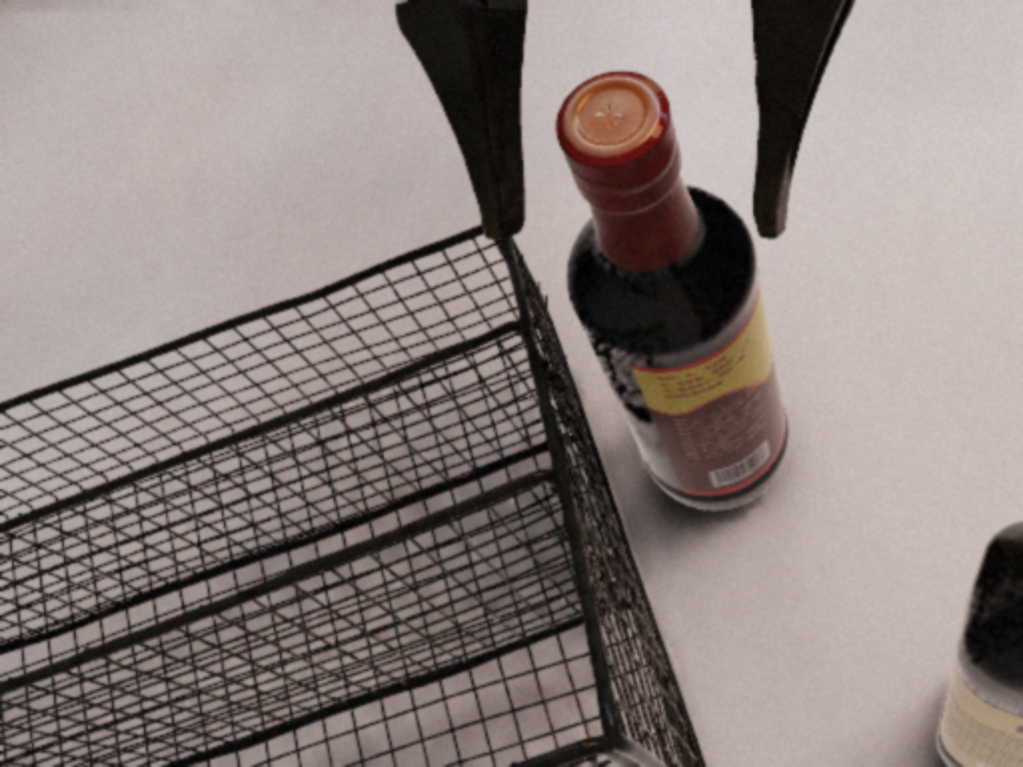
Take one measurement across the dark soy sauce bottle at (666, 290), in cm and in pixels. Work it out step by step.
Real size ≈ 6.0 cm
Edge pixels: (573, 308), (759, 273)
Size in the image = √((759 - 573)² + (308 - 273)²) = 189 px
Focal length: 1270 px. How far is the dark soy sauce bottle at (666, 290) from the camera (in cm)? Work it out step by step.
Depth = focal length · real size / size in the image = 1270 · 6.0 / 189 = 40.3 cm
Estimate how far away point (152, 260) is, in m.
0.68
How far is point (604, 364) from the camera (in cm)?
43.9
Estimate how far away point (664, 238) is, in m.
0.37
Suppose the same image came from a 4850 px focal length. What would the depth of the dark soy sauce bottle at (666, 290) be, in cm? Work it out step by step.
Depth = focal length · real size / size in the image = 4850 · 6.0 / 189 = 154.0 cm
